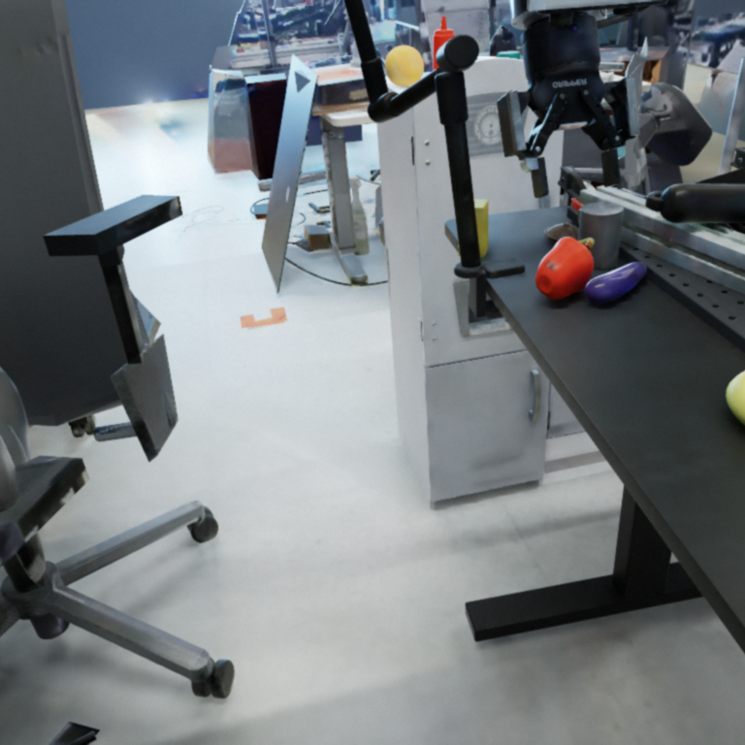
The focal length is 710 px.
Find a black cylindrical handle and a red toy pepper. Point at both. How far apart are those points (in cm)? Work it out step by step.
Black cylindrical handle: at (683, 201), depth ≈ 69.1 cm
Red toy pepper: at (571, 256), depth ≈ 69.0 cm
Difference in the image plane ≈ 12.1 cm
Depth difference = 69.1 - 69.0 = 0.1 cm
Distance = √(difference in the image plane² + depth difference²) = √(12.1² + 0.1²) = 12.1 cm
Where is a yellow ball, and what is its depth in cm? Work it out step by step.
Pixel: (404, 73)
Edge pixels: (385, 65), (423, 65)
Apparent size = 423 - 385 = 38 px
True size ≈ 6.6 cm
Depth = focal length × true size / apparent size = 710 × 6.6 / 38 = 123.3 cm
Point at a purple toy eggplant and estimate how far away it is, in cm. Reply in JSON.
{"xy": [600, 290], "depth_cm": 68.3}
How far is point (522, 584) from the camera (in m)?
1.320
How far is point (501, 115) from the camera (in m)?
0.716
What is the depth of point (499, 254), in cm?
82.6
